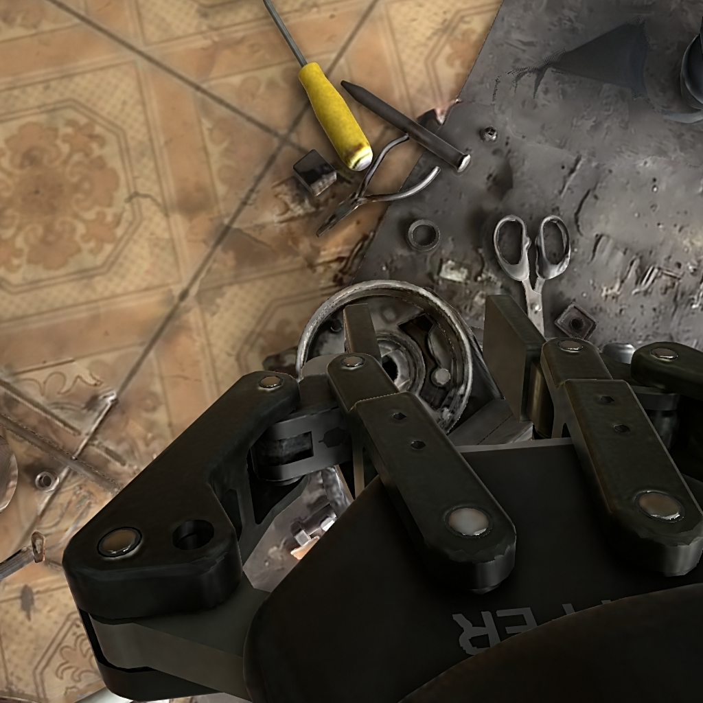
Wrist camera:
The hand is nearer to either pixel (686, 196) or the small pliers at pixel (336, 218), and that one is the small pliers at pixel (336, 218).
In the end effector's own frame, reaching pixel (119, 121) takes a move of 20 cm left, 3 cm up and 38 cm forward.
The grey scissors at pixel (546, 268) is located 33 cm from the end effector's fingertips.
Lining the jaws up with pixel (636, 144) requires a translation of 24 cm right and 2 cm up.
The separation between the fingertips and the black block at pixel (321, 174) measures 33 cm.
